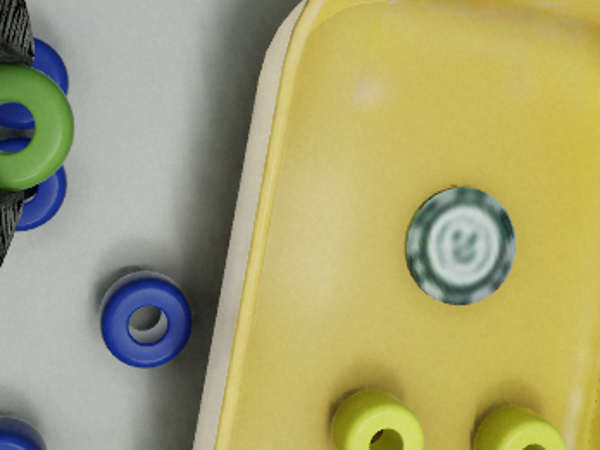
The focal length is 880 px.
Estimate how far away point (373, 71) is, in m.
0.297
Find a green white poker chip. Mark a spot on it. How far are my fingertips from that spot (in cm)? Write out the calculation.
Where the fingertips would meet: pixel (9, 126), depth ~ 20.1 cm
Green white poker chip: pixel (456, 271), depth ~ 30.4 cm
Forward = object depth - fingertip depth = 30.4 - 20.1 = 10.3 cm
Right of the fingertips ~ 12.0 cm
Down from the fingertips ~ 4.7 cm
Total distance = sqrt(forward**2 + right**2 + down**2) = sqrt(10.3**2 + 12.0**2 + 4.7**2) = 16.5 cm
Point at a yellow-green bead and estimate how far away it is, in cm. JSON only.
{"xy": [354, 435], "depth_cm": 27.9}
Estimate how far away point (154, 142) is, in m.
0.282
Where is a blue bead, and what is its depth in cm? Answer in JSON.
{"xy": [25, 447], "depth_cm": 25.6}
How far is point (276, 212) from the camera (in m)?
0.290
